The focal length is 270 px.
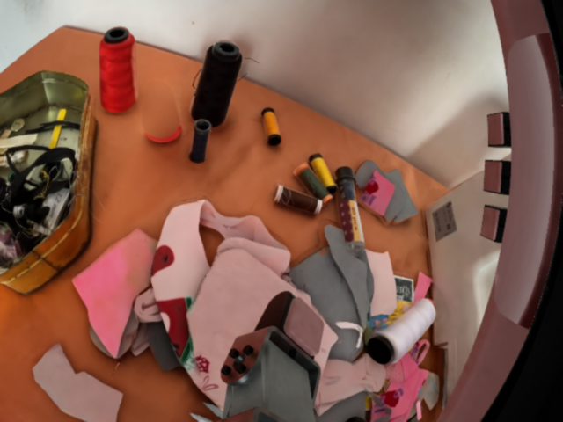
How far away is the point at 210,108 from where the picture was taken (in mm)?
301

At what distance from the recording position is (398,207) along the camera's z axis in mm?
383

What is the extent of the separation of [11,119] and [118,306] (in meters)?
0.292

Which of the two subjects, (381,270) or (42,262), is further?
(381,270)

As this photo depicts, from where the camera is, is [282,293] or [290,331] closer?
[290,331]

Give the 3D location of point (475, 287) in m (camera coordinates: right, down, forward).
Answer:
(0.258, 0.103, 0.283)

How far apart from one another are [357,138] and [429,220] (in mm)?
192

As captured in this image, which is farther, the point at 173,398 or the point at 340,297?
the point at 340,297

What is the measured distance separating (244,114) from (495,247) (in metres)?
0.396

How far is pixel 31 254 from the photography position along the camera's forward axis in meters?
0.140

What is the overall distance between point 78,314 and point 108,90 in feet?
0.807

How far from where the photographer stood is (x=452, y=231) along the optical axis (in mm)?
349

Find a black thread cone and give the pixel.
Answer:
(213,100)

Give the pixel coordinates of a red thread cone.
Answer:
[121, 66]

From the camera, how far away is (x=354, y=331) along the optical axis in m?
0.267

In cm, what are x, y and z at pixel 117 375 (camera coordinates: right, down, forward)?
(-14.2, 14.3, 17.1)

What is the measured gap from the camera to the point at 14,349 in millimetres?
133

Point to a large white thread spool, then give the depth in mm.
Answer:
(414, 322), 266 mm

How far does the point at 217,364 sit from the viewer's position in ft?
0.628

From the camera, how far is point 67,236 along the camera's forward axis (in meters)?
0.173
